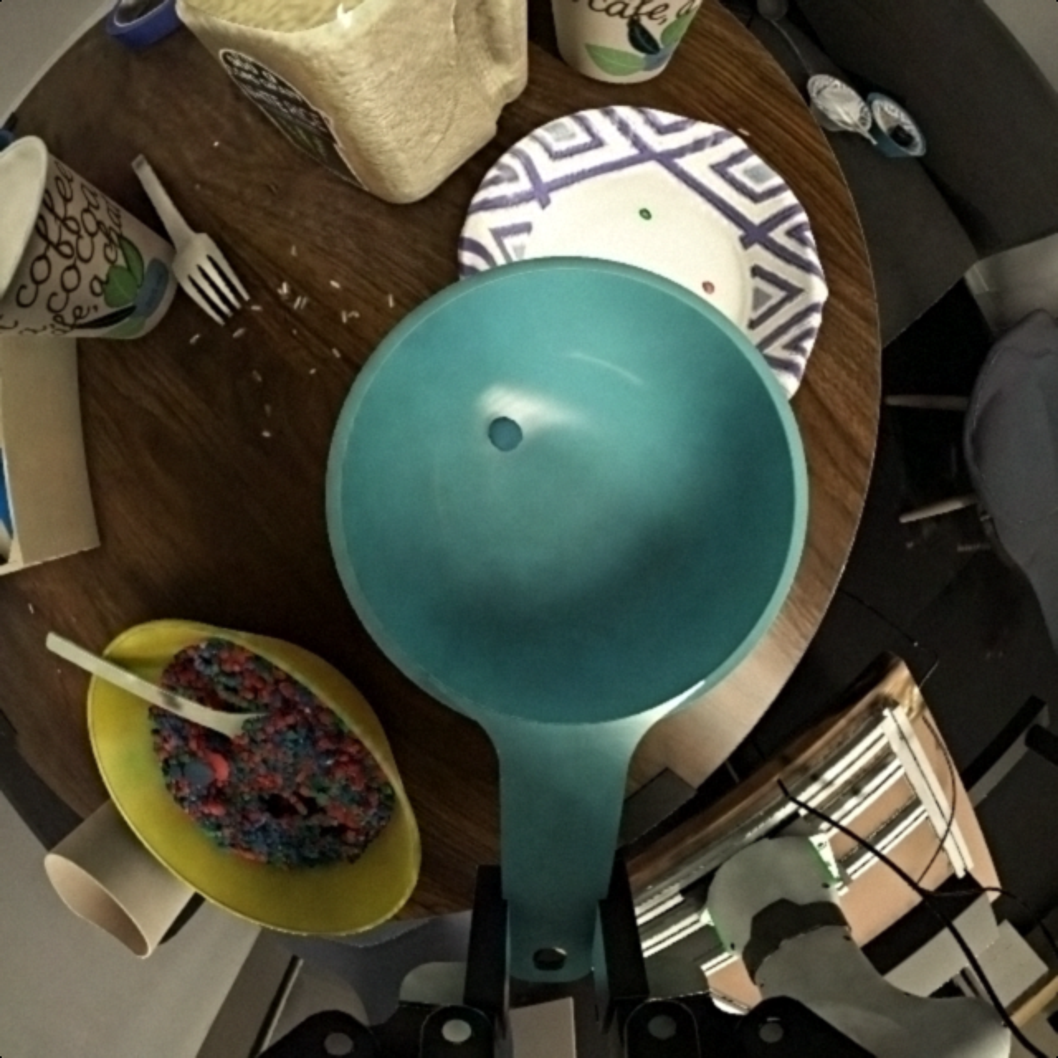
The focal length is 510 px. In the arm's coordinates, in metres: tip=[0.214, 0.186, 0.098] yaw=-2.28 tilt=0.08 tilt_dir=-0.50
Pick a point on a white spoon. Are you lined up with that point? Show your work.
White spoon: pixel (159, 698)
Going straight down, the gripper lands at: (544, 668)
Offset right in the image ≈ -0.170 m
Offset up in the image ≈ -0.003 m
Image right, in the arm's axes = (cos(yaw), sin(yaw)) = (cos(-2.28), sin(-2.28)) = (-0.651, -0.759)
Image up, in the arm's axes = (-sin(yaw), cos(yaw)) = (0.759, -0.651)
Move = offset right · image right + offset up · image up = -0.170 · (-0.651, -0.759) + (-0.003) · (0.759, -0.651) = (0.108, 0.131) m
New position = tip + move = (0.214, 0.186) + (0.108, 0.131) = (0.322, 0.317) m
Distance to move = √(0.108² + 0.131²) = 0.170 m
Lined up (within 0.02 m)? 0.170 ≥ 0.02, so no
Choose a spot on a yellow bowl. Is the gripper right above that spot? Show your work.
Yellow bowl: pixel (346, 903)
Going straight down, the gripper lands at: (544, 668)
Offset right in the image ≈ -0.098 m
Offset up in the image ≈ -0.117 m
Image right, in the arm's axes = (cos(yaw), sin(yaw)) = (cos(-2.28), sin(-2.28)) = (-0.651, -0.759)
Image up, in the arm's axes = (-sin(yaw), cos(yaw)) = (0.759, -0.651)
Move = offset right · image right + offset up · image up = -0.098 · (-0.651, -0.759) + (-0.117) · (0.759, -0.651) = (-0.025, 0.151) m
New position = tip + move = (0.214, 0.186) + (-0.025, 0.151) = (0.189, 0.337) m
Distance to move = √((-0.025)² + 0.151²) = 0.153 m
Lined up (within 0.02 m)? 0.153 ≥ 0.02, so no
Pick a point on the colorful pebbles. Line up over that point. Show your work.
Colorful pebbles: pixel (281, 748)
Going straight down, the gripper lands at: (544, 668)
Offset right in the image ≈ -0.122 m
Offset up in the image ≈ -0.034 m
Image right, in the arm's axes = (cos(yaw), sin(yaw)) = (cos(-2.28), sin(-2.28)) = (-0.651, -0.759)
Image up, in the arm's axes = (-sin(yaw), cos(yaw)) = (0.759, -0.651)
Move = offset right · image right + offset up · image up = -0.122 · (-0.651, -0.759) + (-0.034) · (0.759, -0.651) = (0.054, 0.115) m
New position = tip + move = (0.214, 0.186) + (0.054, 0.115) = (0.268, 0.301) m
Distance to move = √(0.054² + 0.115²) = 0.127 m
Lined up before the move (within 0.02 m)? 0.127 ≥ 0.02, so no
